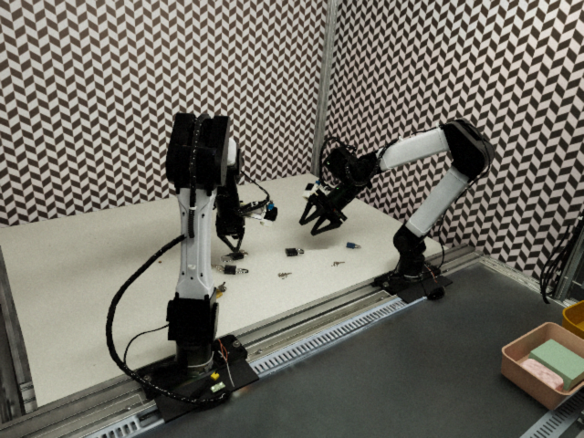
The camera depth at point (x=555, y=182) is 1.114 metres.
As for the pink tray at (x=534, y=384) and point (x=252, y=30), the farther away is point (x=252, y=30).
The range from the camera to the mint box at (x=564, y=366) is 0.851 metres.
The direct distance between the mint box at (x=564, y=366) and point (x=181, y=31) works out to 1.312 metres.
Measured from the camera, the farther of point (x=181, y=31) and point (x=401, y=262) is point (x=181, y=31).
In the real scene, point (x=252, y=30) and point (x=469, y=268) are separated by 1.024 metres, point to point.
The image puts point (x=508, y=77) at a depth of 1.153 metres.
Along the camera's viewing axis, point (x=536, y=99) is 1.110 metres out.
